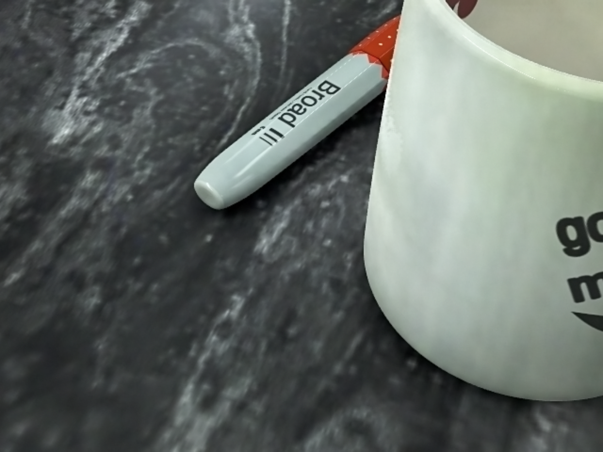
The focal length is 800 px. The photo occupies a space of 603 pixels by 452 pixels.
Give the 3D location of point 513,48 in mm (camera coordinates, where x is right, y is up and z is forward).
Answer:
(64, 54, 241)

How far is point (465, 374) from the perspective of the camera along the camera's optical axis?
0.22 m

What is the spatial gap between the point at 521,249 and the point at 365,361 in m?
0.07

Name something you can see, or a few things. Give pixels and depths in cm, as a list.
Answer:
- marker (281, 144): 27.3 cm

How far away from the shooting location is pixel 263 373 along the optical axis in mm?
228

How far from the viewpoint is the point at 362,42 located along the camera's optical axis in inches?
12.25

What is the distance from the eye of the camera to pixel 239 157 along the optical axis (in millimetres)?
267

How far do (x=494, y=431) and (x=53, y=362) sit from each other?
0.13 meters

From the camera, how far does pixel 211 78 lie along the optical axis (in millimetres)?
319

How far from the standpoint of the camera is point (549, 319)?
0.624ft

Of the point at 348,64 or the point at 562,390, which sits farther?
the point at 348,64

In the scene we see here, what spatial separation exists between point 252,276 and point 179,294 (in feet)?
0.08

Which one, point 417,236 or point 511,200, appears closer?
point 511,200

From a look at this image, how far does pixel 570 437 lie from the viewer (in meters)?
0.21

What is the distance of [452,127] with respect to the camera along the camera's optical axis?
171 millimetres

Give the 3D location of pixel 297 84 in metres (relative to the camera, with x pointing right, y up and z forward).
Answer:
(-0.002, 0.056, 0.316)

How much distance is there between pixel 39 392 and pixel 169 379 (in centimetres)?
3.6

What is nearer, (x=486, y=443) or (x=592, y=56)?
(x=486, y=443)
